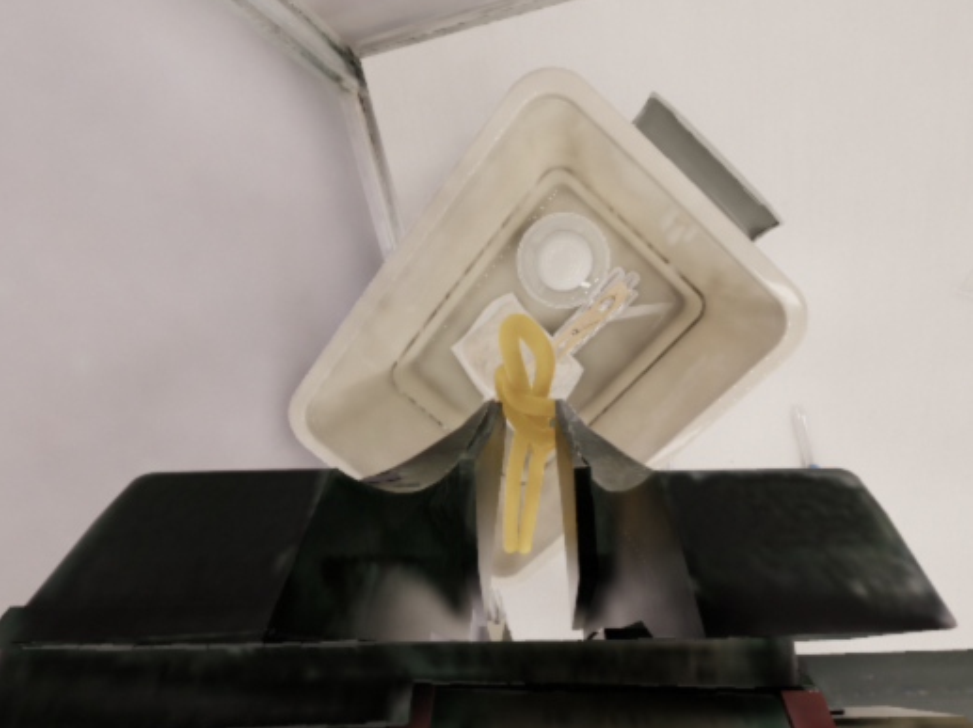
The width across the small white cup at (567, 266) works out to 4.2 centimeters.
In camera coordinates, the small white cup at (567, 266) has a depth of 24.5 centimeters.
